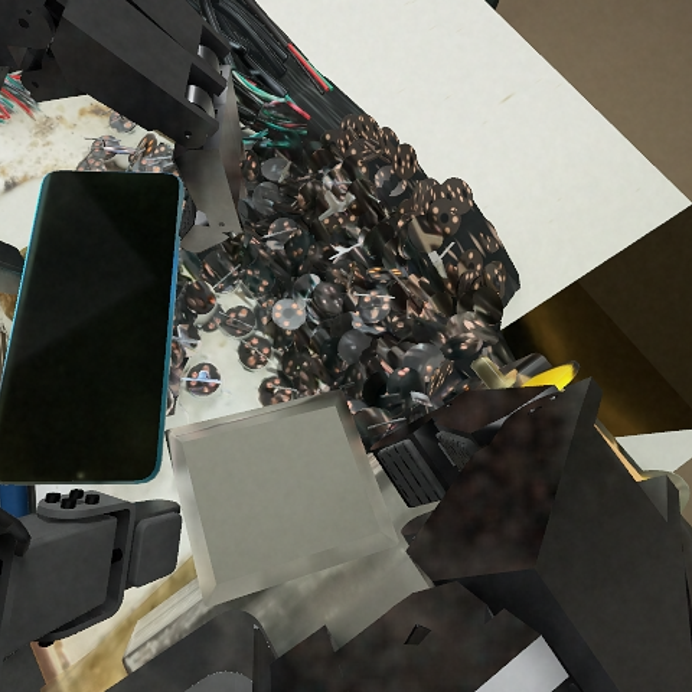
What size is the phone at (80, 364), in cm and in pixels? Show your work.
Actual size ≈ 15.9 cm
Edges: (71, 484), (97, 171)
Apparent size = √((97 - 71)² + (484 - 171)²) = 314 px
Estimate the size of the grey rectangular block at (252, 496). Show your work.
Actual size ≈ 6.8 cm
Edges: (184, 519), (368, 459)
Apparent size = √((368 - 184)² + (519 - 459)²) = 194 px
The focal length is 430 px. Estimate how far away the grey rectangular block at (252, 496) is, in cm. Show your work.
Depth = focal length · actual size / apparent size = 430 · 6.8 / 194 = 15.1 cm
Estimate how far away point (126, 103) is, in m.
0.146
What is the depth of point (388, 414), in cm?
26.4
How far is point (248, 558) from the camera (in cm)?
13.4
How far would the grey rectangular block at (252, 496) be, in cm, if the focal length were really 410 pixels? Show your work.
Depth = focal length · actual size / apparent size = 410 · 6.8 / 194 = 14.4 cm
